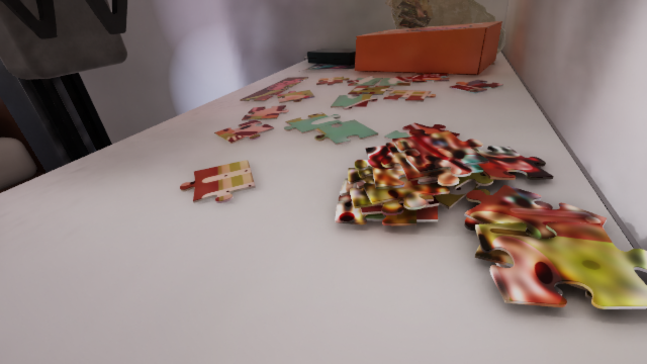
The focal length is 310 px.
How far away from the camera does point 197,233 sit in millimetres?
192

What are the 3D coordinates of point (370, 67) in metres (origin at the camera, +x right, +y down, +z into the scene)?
(0.086, -0.209, 0.564)

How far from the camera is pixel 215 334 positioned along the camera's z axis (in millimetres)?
129

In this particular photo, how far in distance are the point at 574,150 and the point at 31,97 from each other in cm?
80.4

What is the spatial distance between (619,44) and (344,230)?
0.199m

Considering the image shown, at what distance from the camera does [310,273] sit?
153mm

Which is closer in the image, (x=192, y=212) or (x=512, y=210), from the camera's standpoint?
(x=512, y=210)

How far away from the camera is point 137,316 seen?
141 millimetres

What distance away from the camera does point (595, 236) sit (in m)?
0.141

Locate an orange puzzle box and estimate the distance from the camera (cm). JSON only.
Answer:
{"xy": [377, 53], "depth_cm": 54.9}

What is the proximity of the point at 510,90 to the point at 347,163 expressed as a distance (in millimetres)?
272

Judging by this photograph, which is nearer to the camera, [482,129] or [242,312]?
[242,312]

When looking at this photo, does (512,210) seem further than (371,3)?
No

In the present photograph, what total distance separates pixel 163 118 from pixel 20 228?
1.024 m

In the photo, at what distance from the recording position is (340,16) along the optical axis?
751 millimetres

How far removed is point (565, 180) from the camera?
0.664 ft

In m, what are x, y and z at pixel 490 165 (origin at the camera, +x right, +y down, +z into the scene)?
(0.115, -0.011, 0.213)

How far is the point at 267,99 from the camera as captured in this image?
0.469 metres
